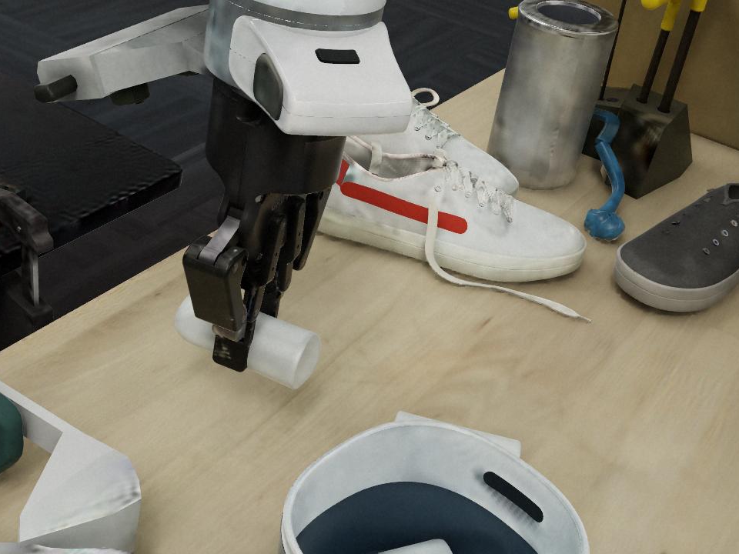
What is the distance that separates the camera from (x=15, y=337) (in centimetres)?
85.2

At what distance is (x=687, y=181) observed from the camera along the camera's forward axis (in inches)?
41.31

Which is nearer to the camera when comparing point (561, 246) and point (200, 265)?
point (200, 265)

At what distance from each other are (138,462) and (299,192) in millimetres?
201

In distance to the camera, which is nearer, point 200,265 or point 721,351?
point 200,265

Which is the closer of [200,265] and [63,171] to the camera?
[200,265]

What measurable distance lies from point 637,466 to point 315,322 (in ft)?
0.810

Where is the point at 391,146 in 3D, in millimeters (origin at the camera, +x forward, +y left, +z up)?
(933, -20, 117)

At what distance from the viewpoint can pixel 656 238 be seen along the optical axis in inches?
34.06

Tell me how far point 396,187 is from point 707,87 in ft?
1.519

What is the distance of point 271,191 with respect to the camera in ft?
1.770

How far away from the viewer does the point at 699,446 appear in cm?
71.2

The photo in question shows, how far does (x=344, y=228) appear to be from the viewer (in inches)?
33.52

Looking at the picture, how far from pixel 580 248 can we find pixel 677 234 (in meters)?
0.087

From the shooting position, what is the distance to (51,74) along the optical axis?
51.0 cm

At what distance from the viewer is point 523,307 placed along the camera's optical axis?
0.819 meters

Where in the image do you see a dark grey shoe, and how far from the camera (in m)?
(698, 238), 0.861 m

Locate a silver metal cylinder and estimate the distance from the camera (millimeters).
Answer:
(536, 106), 938 millimeters

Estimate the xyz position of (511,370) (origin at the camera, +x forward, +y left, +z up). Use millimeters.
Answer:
(750, -102, -67)

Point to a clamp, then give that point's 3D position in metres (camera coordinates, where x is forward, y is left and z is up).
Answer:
(31,312), at (0.821, 0.269, -0.028)
